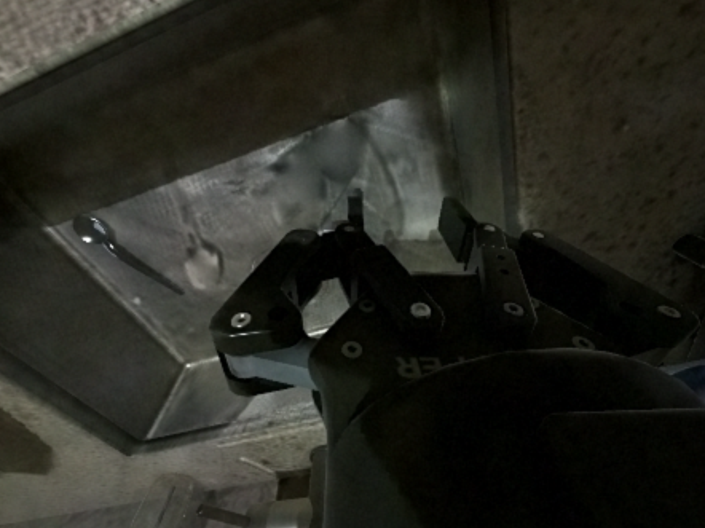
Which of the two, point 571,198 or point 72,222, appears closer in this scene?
point 571,198

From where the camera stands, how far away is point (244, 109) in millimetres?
304

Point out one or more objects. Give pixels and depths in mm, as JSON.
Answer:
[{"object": "spoon", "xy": [83, 224], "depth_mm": 377}]

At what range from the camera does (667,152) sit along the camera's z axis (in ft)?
0.58

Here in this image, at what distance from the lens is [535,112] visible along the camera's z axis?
0.541 ft

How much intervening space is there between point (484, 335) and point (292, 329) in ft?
0.17

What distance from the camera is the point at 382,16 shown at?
25.7 cm

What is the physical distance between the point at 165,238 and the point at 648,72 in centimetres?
49.1

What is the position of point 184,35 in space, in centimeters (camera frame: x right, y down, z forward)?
(-11.5, -15.7, 19.1)

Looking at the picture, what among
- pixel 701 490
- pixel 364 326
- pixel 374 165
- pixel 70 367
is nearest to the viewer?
pixel 701 490

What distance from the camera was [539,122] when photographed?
168mm

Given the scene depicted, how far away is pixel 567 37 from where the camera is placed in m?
0.14

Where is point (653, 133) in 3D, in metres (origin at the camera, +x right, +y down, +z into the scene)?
(0.188, -0.082, 0.171)

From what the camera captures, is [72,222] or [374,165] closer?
[374,165]

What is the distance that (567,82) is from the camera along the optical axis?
6.13 inches

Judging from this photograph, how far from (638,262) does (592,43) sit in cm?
17.4

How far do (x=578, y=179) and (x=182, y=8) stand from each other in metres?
0.26

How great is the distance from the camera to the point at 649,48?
0.15 metres
